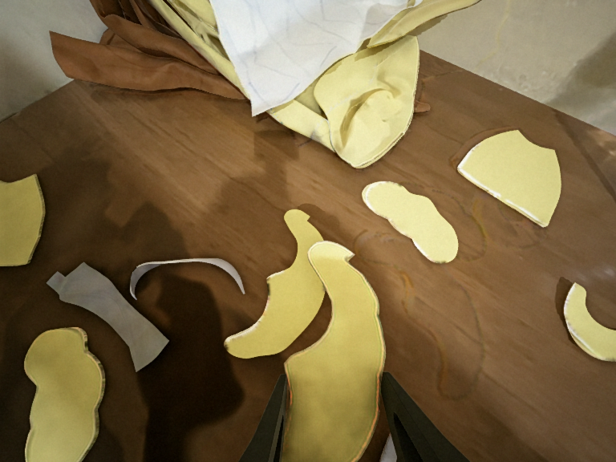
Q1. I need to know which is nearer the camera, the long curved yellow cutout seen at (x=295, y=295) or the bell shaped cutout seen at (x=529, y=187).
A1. the long curved yellow cutout

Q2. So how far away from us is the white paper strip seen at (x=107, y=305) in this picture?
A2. 15.4 centimeters

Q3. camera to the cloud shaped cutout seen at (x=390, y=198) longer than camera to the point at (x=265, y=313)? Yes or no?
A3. yes

